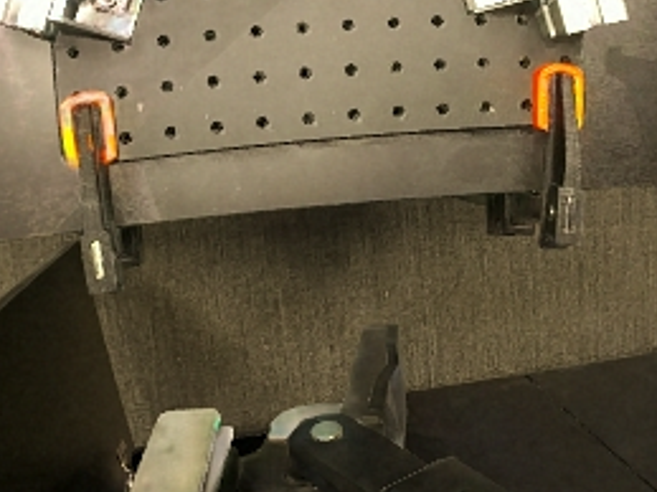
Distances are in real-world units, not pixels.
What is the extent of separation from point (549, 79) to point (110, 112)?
0.25m

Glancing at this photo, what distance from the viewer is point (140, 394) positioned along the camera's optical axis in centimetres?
125.2

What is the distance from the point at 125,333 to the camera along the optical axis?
123.5 cm

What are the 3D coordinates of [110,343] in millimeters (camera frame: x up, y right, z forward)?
(-145, -340, 1235)

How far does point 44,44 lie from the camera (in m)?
0.44

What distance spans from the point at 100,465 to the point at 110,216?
22.75 inches

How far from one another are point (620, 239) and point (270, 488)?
1.29 metres

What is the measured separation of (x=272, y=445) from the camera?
0.12 m

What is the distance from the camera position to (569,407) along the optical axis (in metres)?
1.07

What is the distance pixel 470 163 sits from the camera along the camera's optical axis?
1.571 feet

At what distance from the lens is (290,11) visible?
1.449 feet

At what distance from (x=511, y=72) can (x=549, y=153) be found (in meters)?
0.05

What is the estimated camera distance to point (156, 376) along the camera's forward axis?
49.25 inches

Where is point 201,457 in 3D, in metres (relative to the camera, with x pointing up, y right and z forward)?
(-0.027, -0.017, 0.104)

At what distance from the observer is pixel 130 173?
456mm

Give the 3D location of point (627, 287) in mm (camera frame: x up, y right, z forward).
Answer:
(-66, 507, 1323)

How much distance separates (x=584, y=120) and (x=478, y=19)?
92 mm
